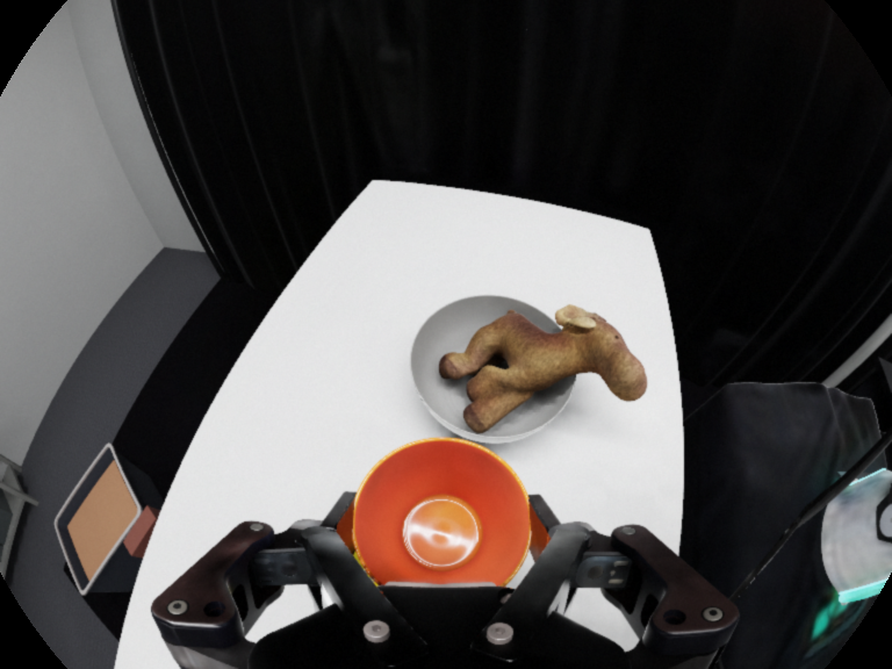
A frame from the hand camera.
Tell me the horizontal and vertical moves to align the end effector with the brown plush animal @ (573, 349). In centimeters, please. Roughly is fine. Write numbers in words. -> Right: twelve centimetres and up: seven centimetres
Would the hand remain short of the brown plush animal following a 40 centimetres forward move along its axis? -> No
